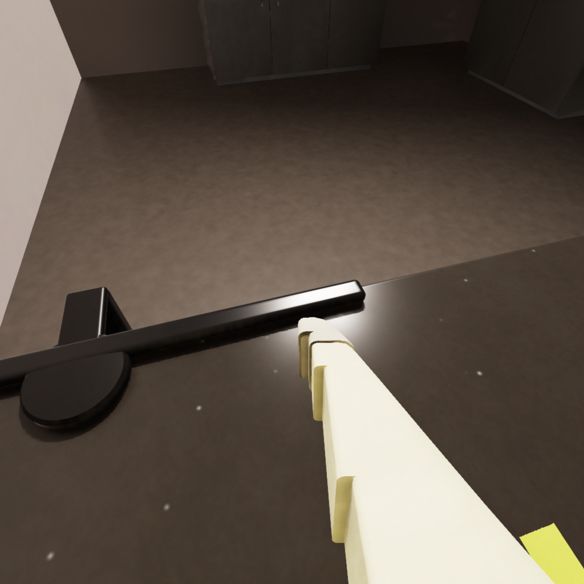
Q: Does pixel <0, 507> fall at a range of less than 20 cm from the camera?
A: yes
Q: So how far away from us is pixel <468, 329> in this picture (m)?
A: Looks like 0.152 m.
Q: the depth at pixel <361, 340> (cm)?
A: The depth is 14.9 cm.
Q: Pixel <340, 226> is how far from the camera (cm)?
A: I'd estimate 137.2 cm.
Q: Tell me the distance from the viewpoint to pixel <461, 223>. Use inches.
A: About 54.3 in from the camera.
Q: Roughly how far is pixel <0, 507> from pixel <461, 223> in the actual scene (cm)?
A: About 151.9 cm, straight-line.
